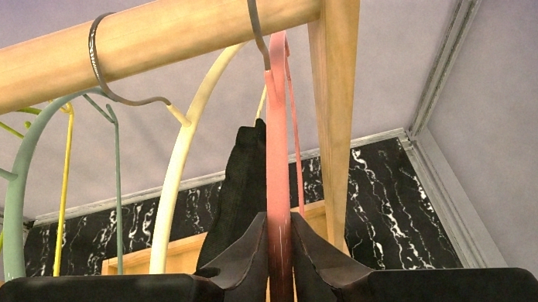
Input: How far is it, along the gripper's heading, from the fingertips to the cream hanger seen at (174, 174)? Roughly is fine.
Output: Along the tool axis, the cream hanger seen at (174, 174) sits beyond the tool tip by 5 centimetres.
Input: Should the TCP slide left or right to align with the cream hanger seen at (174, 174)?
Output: Aligning the TCP with the cream hanger seen at (174, 174) requires a shift to the left.
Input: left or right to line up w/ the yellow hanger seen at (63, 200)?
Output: To grasp the yellow hanger seen at (63, 200), the jaws have to slide left.
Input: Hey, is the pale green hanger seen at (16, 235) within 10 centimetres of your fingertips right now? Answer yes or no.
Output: no
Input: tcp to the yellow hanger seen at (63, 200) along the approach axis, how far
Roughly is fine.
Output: To be level with the yellow hanger seen at (63, 200), the gripper must still advance 12 centimetres.
